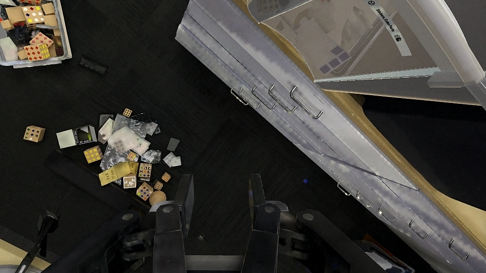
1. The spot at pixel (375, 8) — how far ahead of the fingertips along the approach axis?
13.5 cm
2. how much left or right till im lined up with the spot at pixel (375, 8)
right by 15.7 cm
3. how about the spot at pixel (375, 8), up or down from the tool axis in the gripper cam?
up
